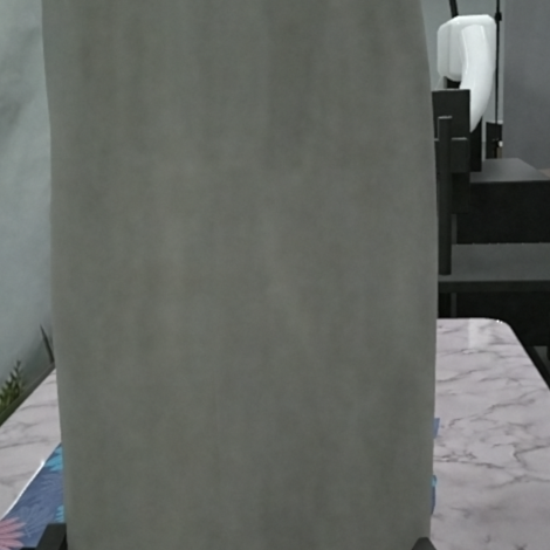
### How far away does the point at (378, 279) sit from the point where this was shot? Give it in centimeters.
13.4

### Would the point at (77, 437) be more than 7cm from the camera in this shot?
Yes

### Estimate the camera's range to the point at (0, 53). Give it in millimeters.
983

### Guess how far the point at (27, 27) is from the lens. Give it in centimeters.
103.9

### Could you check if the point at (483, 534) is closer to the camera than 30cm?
No

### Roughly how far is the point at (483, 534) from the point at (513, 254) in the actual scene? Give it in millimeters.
1297

